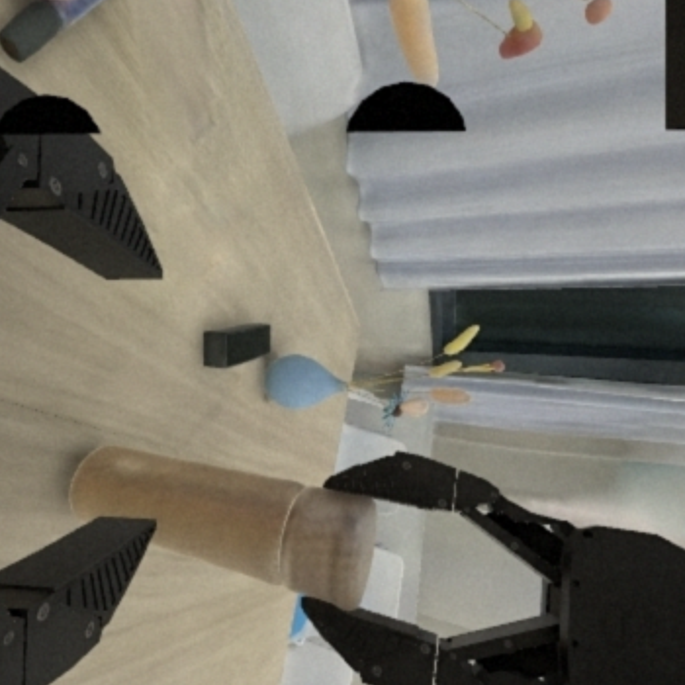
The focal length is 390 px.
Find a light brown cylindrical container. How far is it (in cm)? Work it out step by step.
Position in the image: (212, 511)
Endpoints: (171, 551), (193, 461)
Span in pixels = √((193 - 171)² + (551 - 461)²) = 93 px
Actual span ≈ 6.0 cm
Distance = focal length × actual span / span in pixels = 390 × 6.0 / 93 = 25.2 cm
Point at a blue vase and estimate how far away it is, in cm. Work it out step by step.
Position in the image: (286, 388)
Endpoints: (264, 381), (342, 381)
Span in pixels = 342 - 264 = 78 px
Actual span ≈ 11.7 cm
Distance = focal length × actual span / span in pixels = 390 × 11.7 / 78 = 58.5 cm
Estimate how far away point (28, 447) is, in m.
0.285
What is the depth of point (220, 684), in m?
0.591
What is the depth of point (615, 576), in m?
0.172
